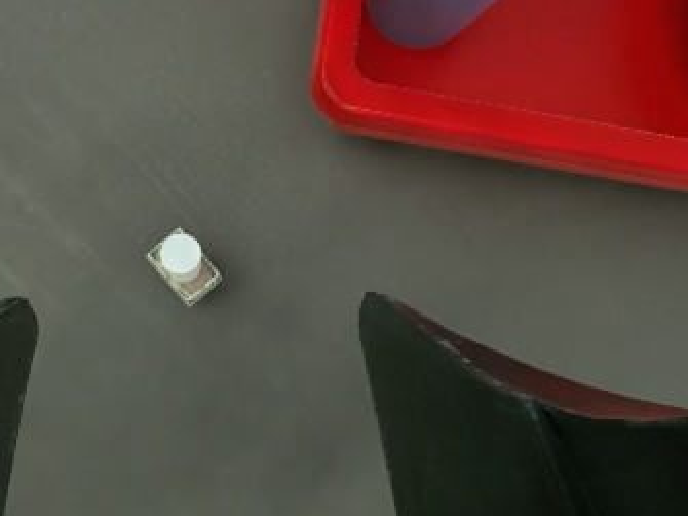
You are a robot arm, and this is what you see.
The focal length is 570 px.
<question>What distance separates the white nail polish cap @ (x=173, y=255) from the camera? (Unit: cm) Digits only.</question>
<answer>20.1</answer>
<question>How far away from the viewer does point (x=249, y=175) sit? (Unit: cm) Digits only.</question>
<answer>28.0</answer>
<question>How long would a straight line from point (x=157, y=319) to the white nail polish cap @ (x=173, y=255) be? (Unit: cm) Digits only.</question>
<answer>7.1</answer>
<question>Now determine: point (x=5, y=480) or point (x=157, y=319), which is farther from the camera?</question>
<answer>point (x=157, y=319)</answer>
